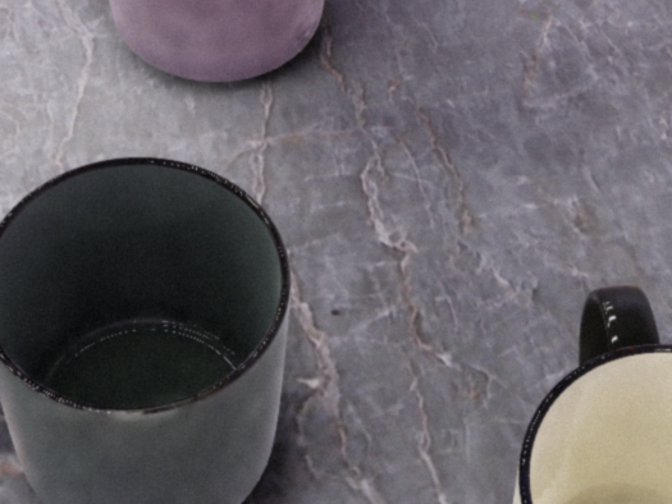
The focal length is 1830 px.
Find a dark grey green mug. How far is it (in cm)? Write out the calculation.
Location: (152, 344)
Edge pixels: (10, 210), (264, 469)
Size in the image = √((264 − 10)² + (469 − 210)²) = 363 px
Real size ≈ 11.2 cm
Depth = focal length × real size / size in the image = 1830 × 11.2 / 363 = 56.5 cm
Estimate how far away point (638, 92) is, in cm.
69.6
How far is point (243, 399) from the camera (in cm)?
52.2
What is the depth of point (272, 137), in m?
0.681
